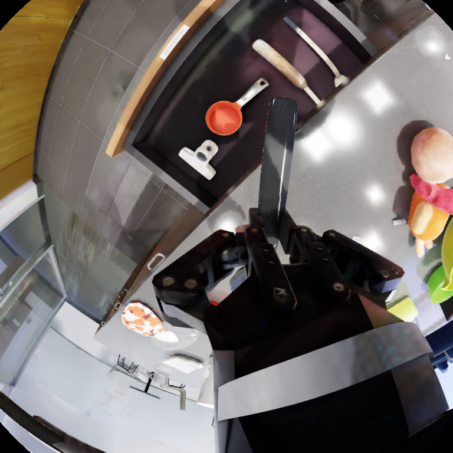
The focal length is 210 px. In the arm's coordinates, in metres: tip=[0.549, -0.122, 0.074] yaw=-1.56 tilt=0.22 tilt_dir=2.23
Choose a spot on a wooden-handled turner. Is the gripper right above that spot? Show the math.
Wooden-handled turner: at (288, 69)
Where the gripper would land: (268, 168)
Gap right in the picture ≈ 0.027 m
Gap up in the picture ≈ 0.152 m
Picture right, in the arm's axes = (cos(yaw), sin(yaw)) = (cos(-1.56), sin(-1.56)) = (0.011, -1.000)
Picture up, in the arm's axes = (-sin(yaw), cos(yaw)) = (1.000, 0.011)
Move = gap right × picture right + gap up × picture up = 0.027 × (0.011, -1.000) + 0.152 × (1.000, 0.011) = (0.152, -0.025) m
New position = tip + move = (0.549, -0.122) + (0.152, -0.025) = (0.701, -0.147) m
Length of the move = √(0.152² + (-0.025)²) = 0.154 m
Lined up (within 0.02 m)? 0.154 ≥ 0.02, so no
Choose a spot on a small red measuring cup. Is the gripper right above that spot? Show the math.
Small red measuring cup: at (230, 116)
Where the gripper would land: (268, 168)
Gap right in the picture ≈ -0.071 m
Gap up in the picture ≈ 0.061 m
Picture right, in the arm's axes = (cos(yaw), sin(yaw)) = (cos(-1.56), sin(-1.56)) = (0.011, -1.000)
Picture up, in the arm's axes = (-sin(yaw), cos(yaw)) = (1.000, 0.011)
Move = gap right × picture right + gap up × picture up = -0.071 × (0.011, -1.000) + 0.061 × (1.000, 0.011) = (0.060, 0.072) m
New position = tip + move = (0.549, -0.122) + (0.060, 0.072) = (0.609, -0.050) m
Length of the move = √(0.060² + 0.072²) = 0.094 m
Lined up (within 0.02 m)? 0.094 ≥ 0.02, so no
